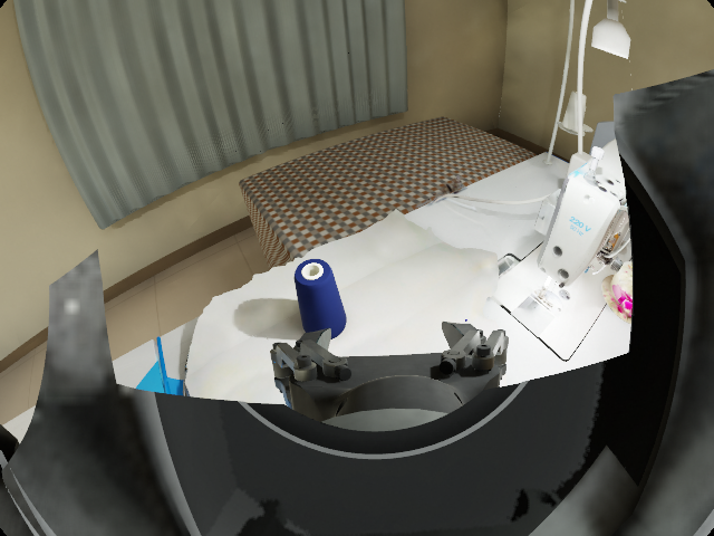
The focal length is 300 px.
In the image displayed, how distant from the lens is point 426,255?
49.9cm

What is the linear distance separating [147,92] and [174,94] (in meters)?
0.15

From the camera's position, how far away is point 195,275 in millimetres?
1676

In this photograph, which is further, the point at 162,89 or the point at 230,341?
the point at 162,89

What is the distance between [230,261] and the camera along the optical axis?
1.73 meters

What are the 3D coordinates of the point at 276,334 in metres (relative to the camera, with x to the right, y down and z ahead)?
(-0.110, 0.090, 0.397)

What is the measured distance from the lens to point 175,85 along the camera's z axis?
114.1cm

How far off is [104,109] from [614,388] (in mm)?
1729

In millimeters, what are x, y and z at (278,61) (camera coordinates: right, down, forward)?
(-430, -1124, 1359)

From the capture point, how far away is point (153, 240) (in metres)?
1.59

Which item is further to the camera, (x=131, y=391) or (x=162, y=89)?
(x=162, y=89)

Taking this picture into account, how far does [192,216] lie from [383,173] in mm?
1406

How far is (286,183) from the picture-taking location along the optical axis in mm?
793

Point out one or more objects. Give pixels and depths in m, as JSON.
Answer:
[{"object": "thread stand", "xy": [569, 35], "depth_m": 0.496}, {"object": "navy thread cone", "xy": [312, 296], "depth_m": 0.327}, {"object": "sewing machine", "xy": [577, 250], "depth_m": 0.317}]

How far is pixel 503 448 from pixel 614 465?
1.2 centimetres

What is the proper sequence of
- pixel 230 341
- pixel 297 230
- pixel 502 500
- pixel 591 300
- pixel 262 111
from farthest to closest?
pixel 262 111
pixel 297 230
pixel 591 300
pixel 230 341
pixel 502 500

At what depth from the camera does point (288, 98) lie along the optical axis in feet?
5.08

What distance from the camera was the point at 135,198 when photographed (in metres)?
1.32
